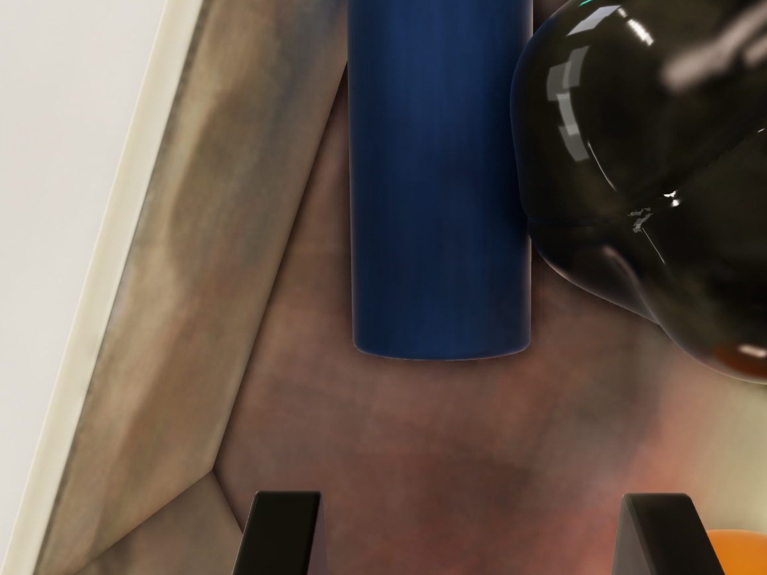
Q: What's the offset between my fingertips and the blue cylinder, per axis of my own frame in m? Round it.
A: Travel 0.00 m to the left, 0.04 m up and 0.04 m forward.
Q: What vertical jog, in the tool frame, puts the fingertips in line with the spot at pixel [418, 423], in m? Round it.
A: The TCP, moving up or down in the gripper's frame to center on the spot at pixel [418, 423], needs to go 0.02 m down.
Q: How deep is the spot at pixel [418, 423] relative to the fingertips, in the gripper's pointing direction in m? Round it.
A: 0.05 m along the approach axis.
